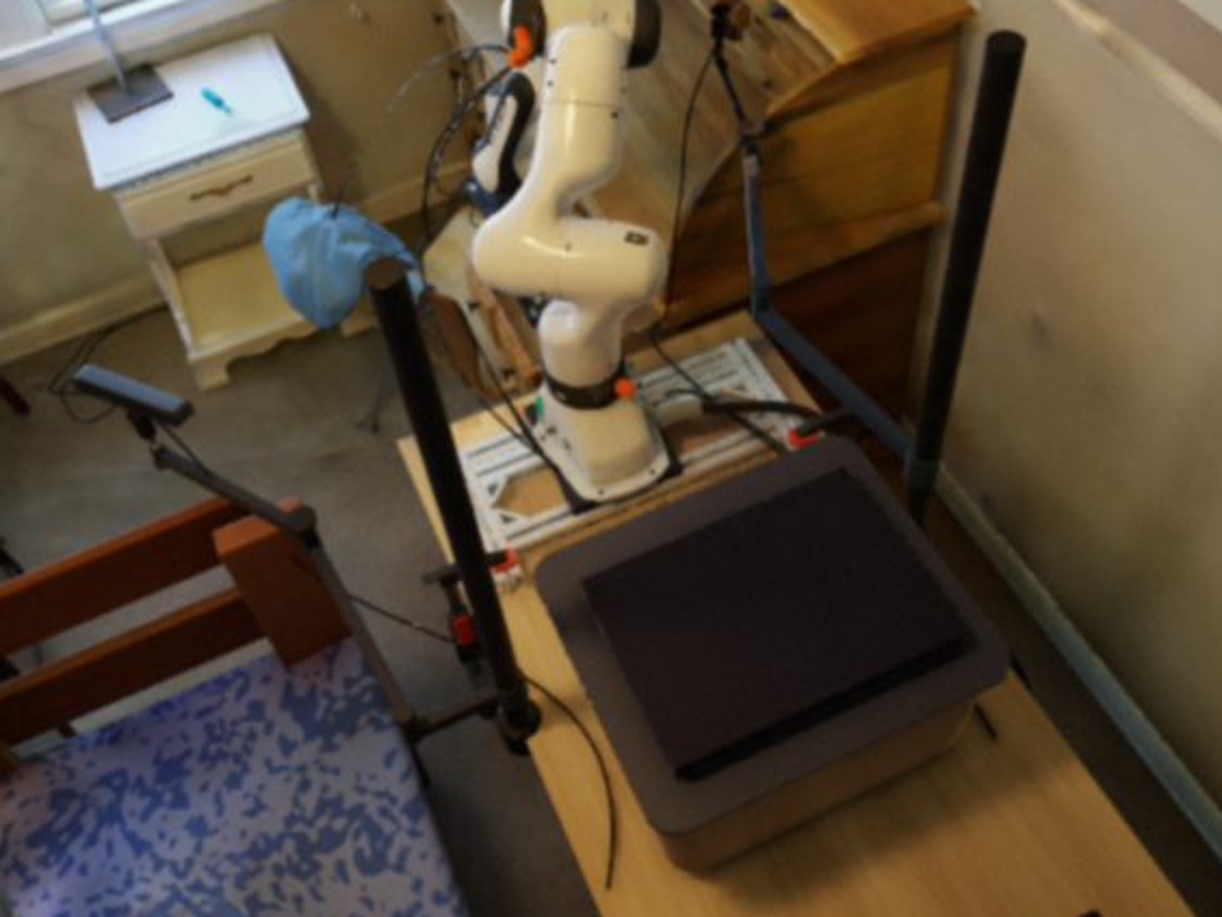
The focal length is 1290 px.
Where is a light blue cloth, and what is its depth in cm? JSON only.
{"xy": [334, 267], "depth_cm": 230.9}
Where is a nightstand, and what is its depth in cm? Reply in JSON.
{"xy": [200, 191], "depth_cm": 280.1}
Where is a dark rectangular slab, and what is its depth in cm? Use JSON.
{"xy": [785, 590], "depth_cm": 148.3}
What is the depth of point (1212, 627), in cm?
206.0
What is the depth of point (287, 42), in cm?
304.7
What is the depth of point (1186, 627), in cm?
213.0
